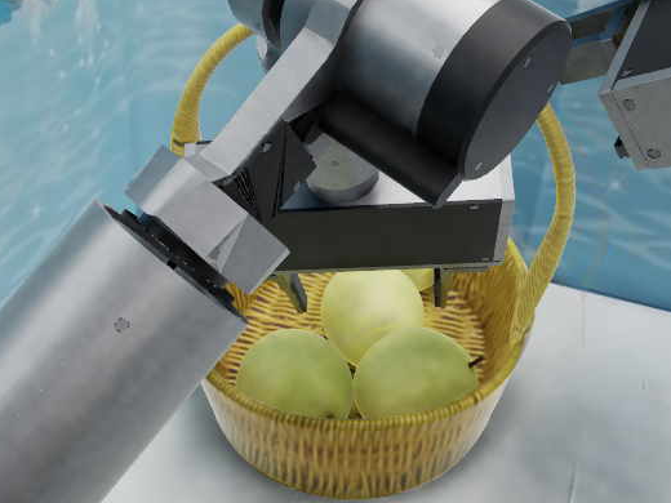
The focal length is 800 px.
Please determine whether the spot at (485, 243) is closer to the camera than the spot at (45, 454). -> no
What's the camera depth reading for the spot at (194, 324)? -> about 8.7 inches
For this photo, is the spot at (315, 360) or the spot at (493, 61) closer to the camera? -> the spot at (493, 61)
